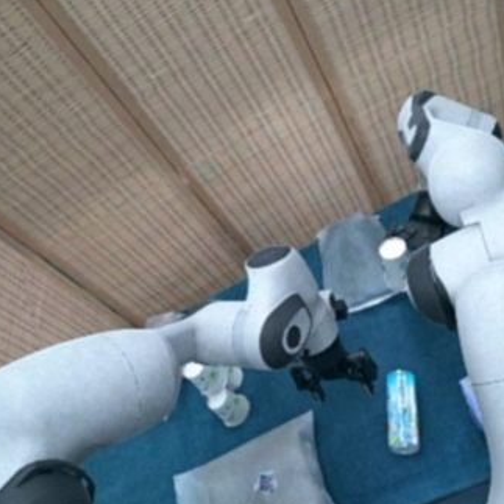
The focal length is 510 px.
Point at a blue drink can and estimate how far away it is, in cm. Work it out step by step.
Position in the image: (401, 443)
Opposite edges: (401, 370), (404, 453)
Apparent size = sqrt((404 - 401)^2 + (453 - 370)^2) = 83 px
Real size: about 15.5 cm
Depth = focal length * real size / apparent size = 510 * 15.5 / 83 = 95.2 cm
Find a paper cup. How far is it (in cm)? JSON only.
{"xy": [225, 409], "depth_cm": 110.1}
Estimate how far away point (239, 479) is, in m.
1.02
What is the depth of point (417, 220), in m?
0.99
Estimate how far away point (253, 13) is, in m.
1.22
